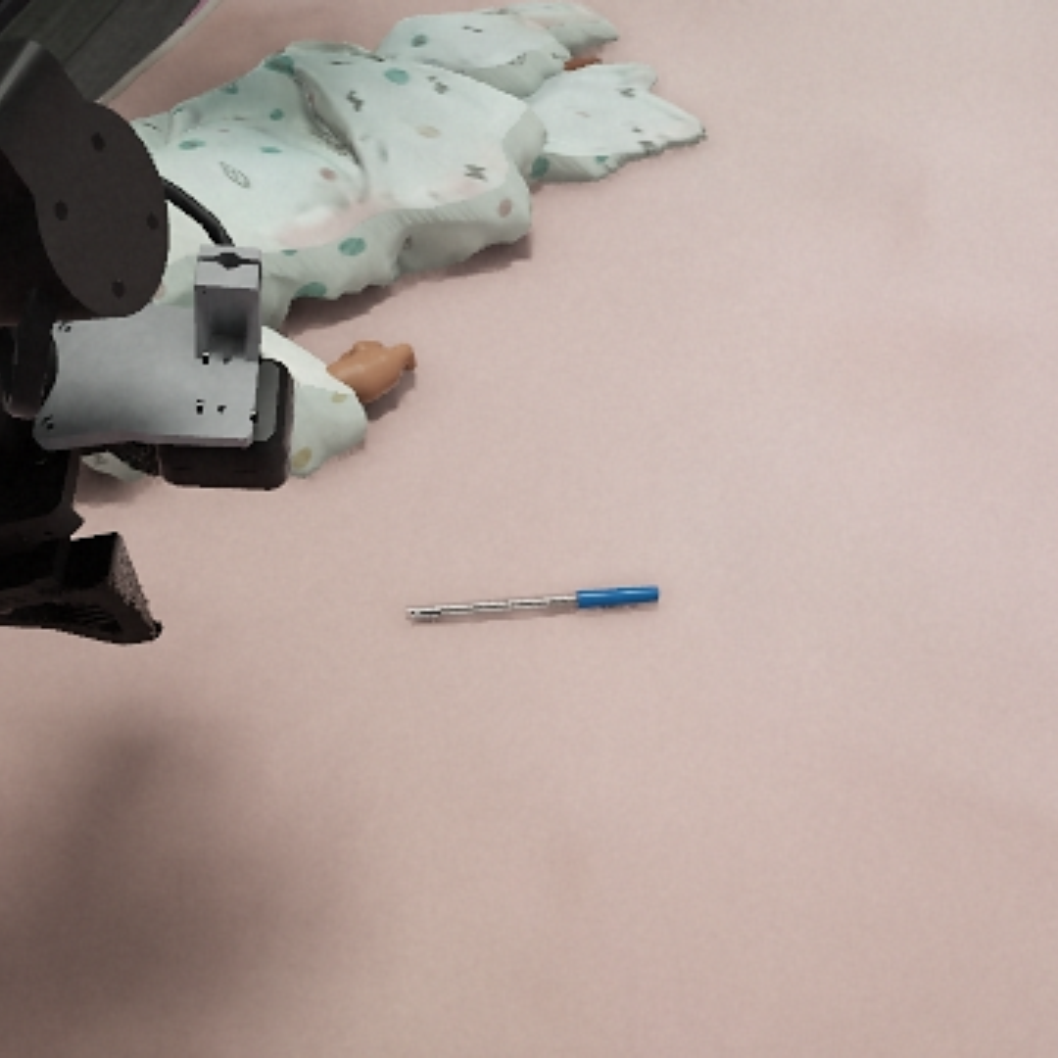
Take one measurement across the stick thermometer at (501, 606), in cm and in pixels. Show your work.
True size ≈ 12.5 cm
Endpoints: (406, 615), (657, 592)
Size in the image = √((657 - 406)² + (615 - 592)²) = 252 px
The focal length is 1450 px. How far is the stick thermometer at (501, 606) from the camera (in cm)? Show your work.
Distance from the camera = focal length × true size / size in the image = 1450 × 12.5 / 252 = 71.9 cm
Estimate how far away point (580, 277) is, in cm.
84.7
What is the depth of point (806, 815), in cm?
67.1
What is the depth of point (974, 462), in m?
0.792
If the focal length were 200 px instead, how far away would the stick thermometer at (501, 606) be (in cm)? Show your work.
Distance from the camera = focal length × true size / size in the image = 200 × 12.5 / 252 = 9.9 cm
